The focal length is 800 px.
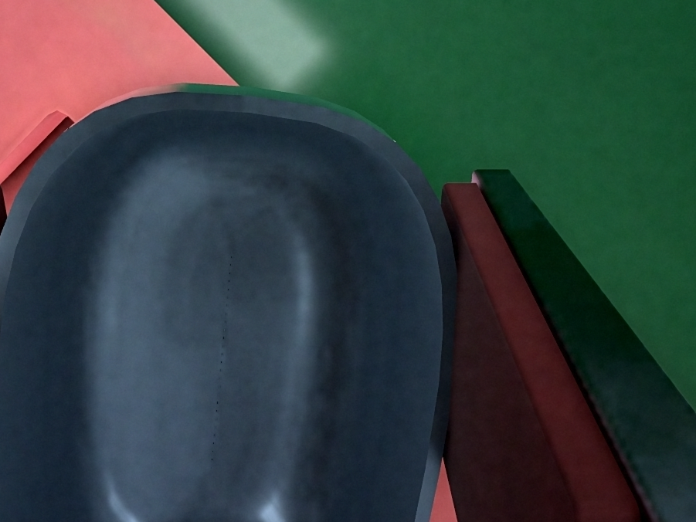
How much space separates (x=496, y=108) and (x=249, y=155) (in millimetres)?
84

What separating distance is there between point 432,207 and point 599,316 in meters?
0.018

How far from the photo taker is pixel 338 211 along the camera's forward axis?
3.23 inches

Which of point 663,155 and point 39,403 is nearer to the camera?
point 39,403

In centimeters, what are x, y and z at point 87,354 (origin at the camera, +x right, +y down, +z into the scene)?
(-2.7, 1.0, 8.3)

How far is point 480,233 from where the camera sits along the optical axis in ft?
0.214

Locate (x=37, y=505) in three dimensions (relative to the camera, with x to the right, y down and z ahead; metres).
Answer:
(-0.032, 0.025, 0.081)

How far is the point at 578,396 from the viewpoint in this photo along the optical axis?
47 mm

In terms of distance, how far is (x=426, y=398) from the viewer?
7.5 centimetres

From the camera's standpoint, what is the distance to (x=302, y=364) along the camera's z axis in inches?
3.50

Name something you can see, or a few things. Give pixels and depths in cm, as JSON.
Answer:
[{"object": "dark grey case", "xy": [146, 301], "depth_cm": 8.4}]

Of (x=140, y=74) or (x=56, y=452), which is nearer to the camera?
(x=56, y=452)

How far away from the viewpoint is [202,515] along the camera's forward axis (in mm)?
94

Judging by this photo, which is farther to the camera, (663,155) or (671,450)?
(663,155)

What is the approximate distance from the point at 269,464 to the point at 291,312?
1.9 cm

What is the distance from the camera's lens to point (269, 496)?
94mm

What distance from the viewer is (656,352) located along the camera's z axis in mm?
163

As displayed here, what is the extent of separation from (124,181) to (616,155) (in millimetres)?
108
